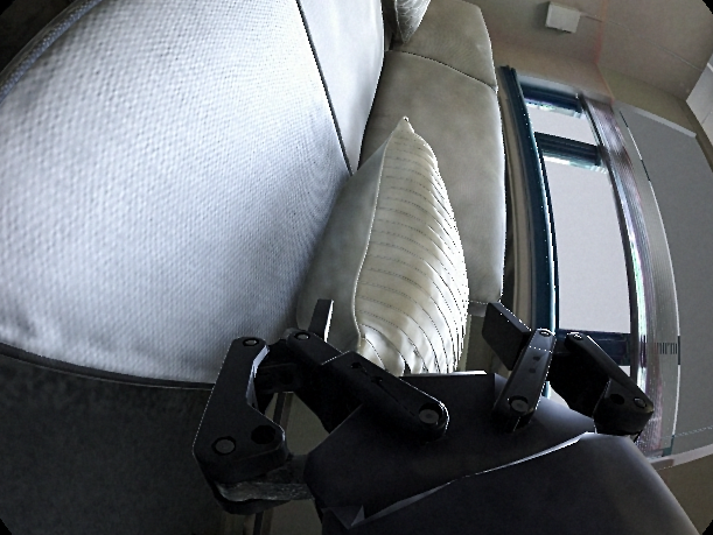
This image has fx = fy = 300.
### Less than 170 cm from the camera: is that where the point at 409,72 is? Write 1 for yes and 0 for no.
1

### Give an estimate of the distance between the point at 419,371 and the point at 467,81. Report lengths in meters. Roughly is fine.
Approximately 1.10 m.

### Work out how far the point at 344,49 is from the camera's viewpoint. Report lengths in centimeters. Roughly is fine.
44 cm or so.

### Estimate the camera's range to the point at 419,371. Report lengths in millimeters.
That's 185 mm.

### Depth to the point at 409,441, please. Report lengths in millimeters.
I'd estimate 64 mm.

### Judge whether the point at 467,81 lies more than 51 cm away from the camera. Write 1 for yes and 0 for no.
1

